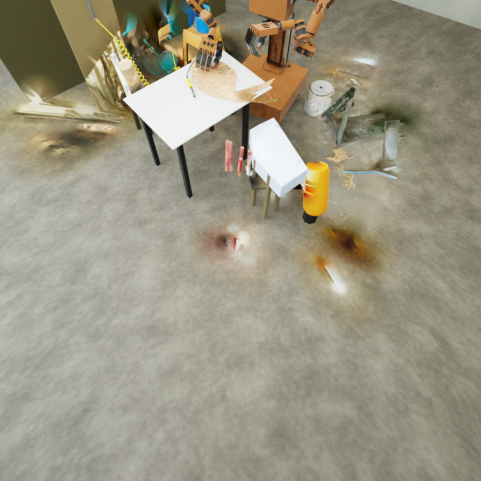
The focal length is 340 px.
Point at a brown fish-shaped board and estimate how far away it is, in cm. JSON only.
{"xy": [225, 79], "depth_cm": 247.6}
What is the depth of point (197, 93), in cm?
241.3
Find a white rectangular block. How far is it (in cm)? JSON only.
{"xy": [283, 153], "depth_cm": 230.1}
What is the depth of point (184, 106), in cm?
235.0
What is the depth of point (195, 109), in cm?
233.8
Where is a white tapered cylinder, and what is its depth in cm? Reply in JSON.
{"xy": [322, 98], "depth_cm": 308.1}
